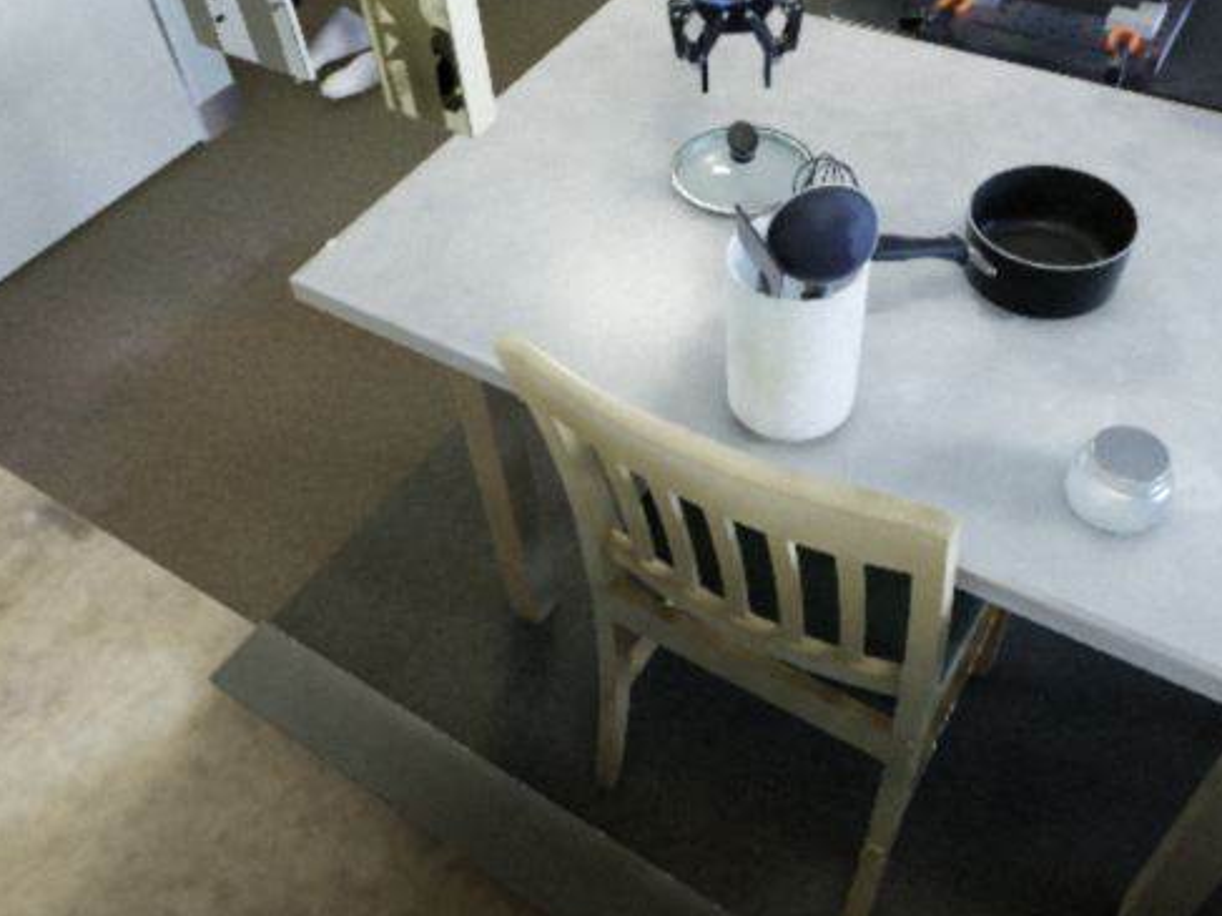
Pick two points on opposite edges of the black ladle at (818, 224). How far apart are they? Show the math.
Physical size ≈ 7.4 cm
Endpoints: (795, 193), (855, 273)
Apparent size = √((855 − 795)² + (273 − 193)²) = 100 px
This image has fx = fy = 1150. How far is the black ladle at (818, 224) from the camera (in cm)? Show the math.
Distance from the camera = focal length × physical size / apparent size = 1150 × 7.4 / 100 = 85.1 cm
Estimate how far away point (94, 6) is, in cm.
243.7
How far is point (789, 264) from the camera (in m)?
0.832
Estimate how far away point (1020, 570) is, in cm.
95.7
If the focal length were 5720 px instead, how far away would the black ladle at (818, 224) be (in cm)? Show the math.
Distance from the camera = focal length × physical size / apparent size = 5720 × 7.4 / 100 = 423.3 cm
